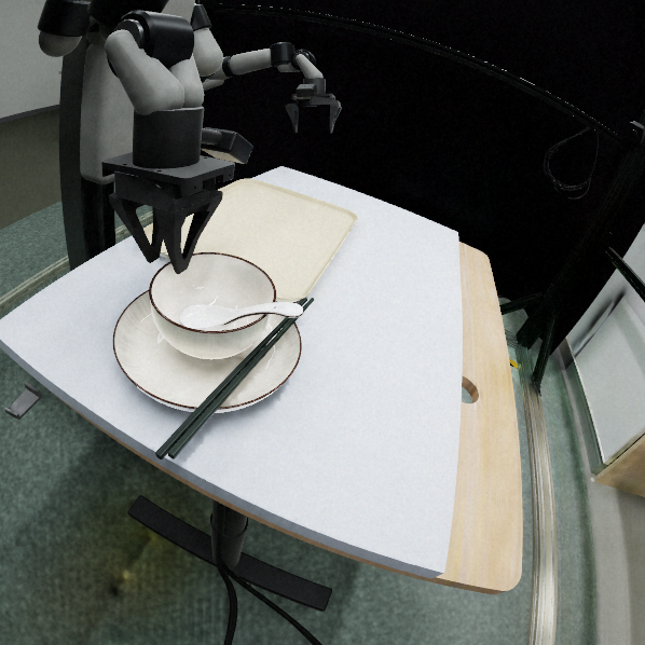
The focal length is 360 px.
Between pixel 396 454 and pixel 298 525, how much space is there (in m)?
0.114

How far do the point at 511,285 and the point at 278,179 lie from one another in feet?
5.211

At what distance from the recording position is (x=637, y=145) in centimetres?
89.9

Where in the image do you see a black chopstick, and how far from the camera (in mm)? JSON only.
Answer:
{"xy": [223, 397], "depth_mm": 266}

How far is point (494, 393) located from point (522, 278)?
160.3 centimetres

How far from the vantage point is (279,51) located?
0.715m

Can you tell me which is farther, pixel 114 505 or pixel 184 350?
pixel 114 505

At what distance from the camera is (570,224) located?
53.93 inches

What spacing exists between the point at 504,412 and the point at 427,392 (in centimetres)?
13.1

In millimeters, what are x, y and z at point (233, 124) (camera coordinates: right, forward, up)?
(-469, 1642, 1038)

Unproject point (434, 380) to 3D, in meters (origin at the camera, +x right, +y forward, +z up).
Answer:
(0.130, 0.398, -0.067)

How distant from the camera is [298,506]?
24.8 centimetres

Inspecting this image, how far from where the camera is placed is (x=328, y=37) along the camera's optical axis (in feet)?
4.094

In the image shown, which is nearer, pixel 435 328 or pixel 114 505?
pixel 435 328

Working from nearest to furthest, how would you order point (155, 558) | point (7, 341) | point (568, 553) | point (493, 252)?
point (7, 341)
point (155, 558)
point (568, 553)
point (493, 252)

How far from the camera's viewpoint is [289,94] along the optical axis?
1.477 metres

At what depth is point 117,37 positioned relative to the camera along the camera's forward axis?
0.164 meters

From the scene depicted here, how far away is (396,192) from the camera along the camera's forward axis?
1.687 m

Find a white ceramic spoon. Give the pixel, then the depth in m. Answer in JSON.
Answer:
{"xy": [215, 323], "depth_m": 0.339}
